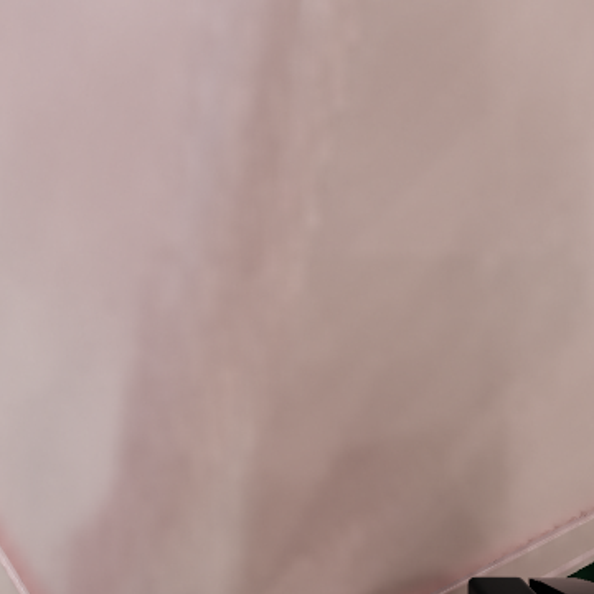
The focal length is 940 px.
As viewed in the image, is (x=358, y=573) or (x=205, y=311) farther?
(x=358, y=573)

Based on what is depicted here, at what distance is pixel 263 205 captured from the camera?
89mm

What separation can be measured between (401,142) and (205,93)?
0.021 m

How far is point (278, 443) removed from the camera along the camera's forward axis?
0.335ft

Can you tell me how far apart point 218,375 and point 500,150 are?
4.1 centimetres

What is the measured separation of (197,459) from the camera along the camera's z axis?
0.099 meters

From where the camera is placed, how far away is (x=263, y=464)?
102 mm

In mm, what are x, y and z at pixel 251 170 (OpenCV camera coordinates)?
(-4, -12, 87)

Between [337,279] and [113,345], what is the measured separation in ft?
0.083

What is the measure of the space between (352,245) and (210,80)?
23 mm

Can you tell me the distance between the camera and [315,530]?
0.113 meters

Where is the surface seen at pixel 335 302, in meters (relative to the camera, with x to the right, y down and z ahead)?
(0.004, 0.001, 0.099)

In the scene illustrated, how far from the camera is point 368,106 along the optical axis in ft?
0.296

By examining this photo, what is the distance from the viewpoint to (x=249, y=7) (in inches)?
3.23

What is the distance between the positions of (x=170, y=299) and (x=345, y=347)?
0.021m

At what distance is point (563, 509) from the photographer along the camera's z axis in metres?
0.156

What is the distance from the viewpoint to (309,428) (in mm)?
105

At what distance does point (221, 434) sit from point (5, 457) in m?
0.041

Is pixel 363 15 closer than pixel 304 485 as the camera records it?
Yes

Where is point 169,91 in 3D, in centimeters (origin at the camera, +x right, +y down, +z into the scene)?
(-1.2, -2.0, 8.9)
